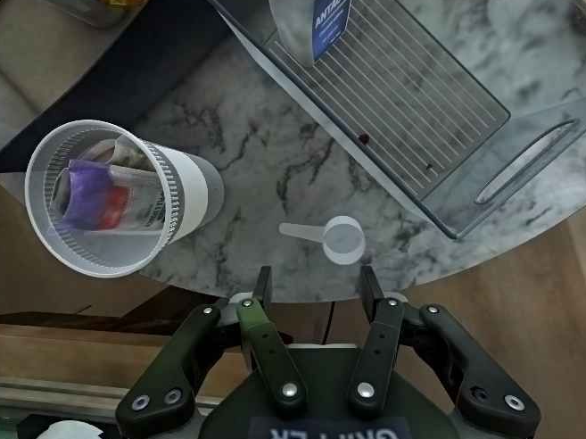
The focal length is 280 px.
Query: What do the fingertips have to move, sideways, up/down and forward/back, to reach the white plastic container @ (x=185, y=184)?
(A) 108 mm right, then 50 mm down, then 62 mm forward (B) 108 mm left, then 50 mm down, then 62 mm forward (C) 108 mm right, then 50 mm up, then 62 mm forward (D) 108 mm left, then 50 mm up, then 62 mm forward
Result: D
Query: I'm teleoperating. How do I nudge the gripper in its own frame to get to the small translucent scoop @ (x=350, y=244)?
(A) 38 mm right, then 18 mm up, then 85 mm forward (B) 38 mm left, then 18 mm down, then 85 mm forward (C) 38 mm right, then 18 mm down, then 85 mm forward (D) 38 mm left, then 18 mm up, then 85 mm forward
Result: C
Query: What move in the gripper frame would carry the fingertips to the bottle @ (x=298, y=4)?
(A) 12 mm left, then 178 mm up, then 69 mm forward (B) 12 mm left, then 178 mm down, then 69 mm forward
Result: A
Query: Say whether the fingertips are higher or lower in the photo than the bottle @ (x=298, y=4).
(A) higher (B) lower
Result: B
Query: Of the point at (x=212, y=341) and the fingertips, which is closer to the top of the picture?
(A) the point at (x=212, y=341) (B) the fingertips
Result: B
